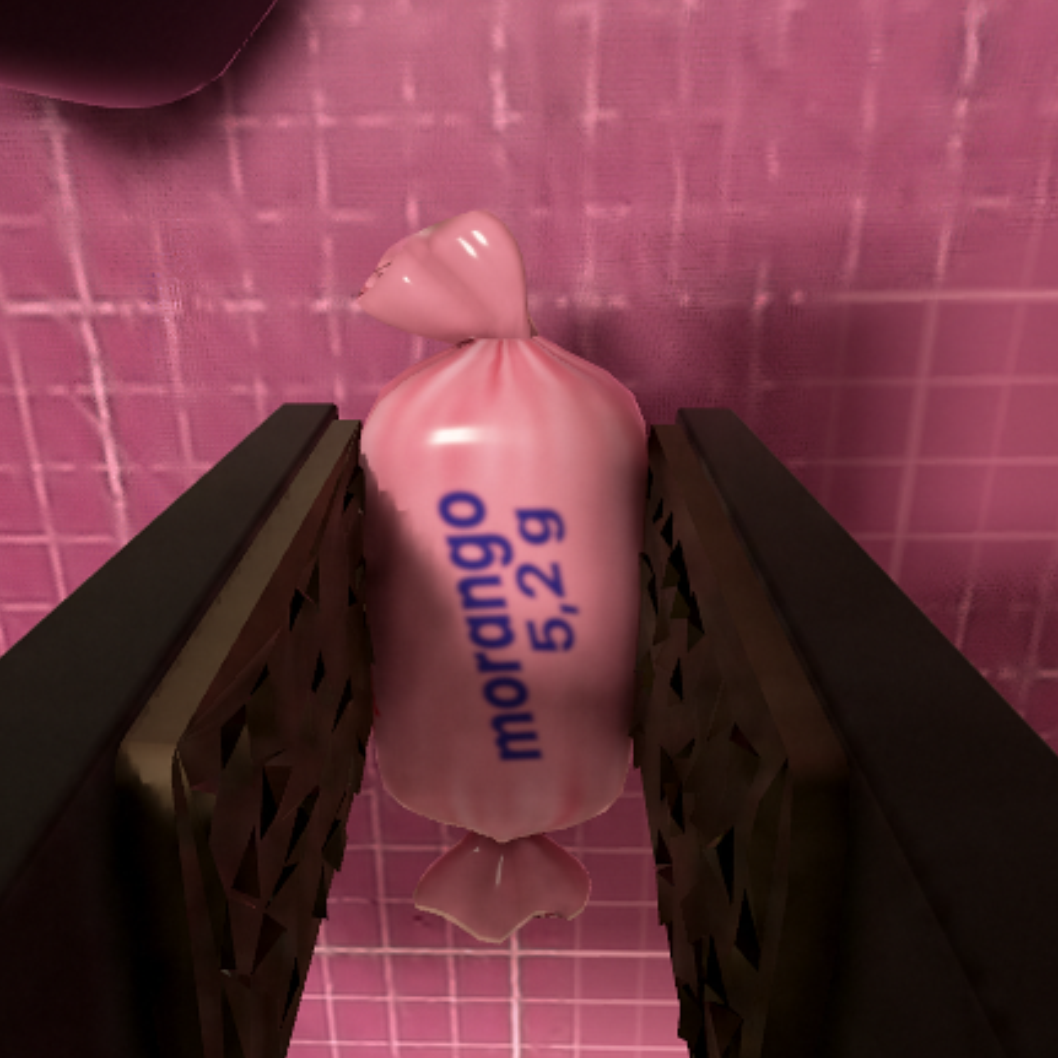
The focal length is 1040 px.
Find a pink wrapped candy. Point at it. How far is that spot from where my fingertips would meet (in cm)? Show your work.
Where the fingertips would meet: at (504, 572), depth ≈ 8.1 cm
Pink wrapped candy: at (543, 732), depth ≈ 7.7 cm
Ahead = object depth − fingertip depth = 7.7 − 8.1 = -0.4 cm
Right of the fingertips ≈ 0.3 cm
Down from the fingertips ≈ 1.2 cm
Total distance = √(ahead² + right² + down²) = √((-0.4)² + 0.3² + 1.2²) = 1.3 cm
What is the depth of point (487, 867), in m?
0.086
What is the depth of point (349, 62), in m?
0.114
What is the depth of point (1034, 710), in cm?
14.4
